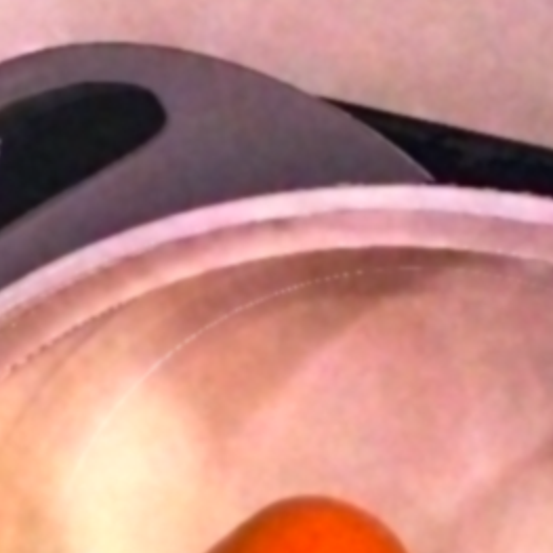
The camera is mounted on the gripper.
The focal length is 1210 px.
> depth of the spot at pixel (343, 381)
In inches, please. Answer in a sentence.
I'd estimate 5.6 in.
> How far does the camera sit from the spot at pixel (438, 301) in inches? Tell me briefly.
Looks like 5.5 in.
> Which is nearer to us in this shot, the spot at pixel (417, 270) or the spot at pixel (43, 240)? Answer in a sentence.
The spot at pixel (43, 240) is in front.
> The spot at pixel (68, 451) — depth in inches? Tell me briefly.
Roughly 5.8 in.
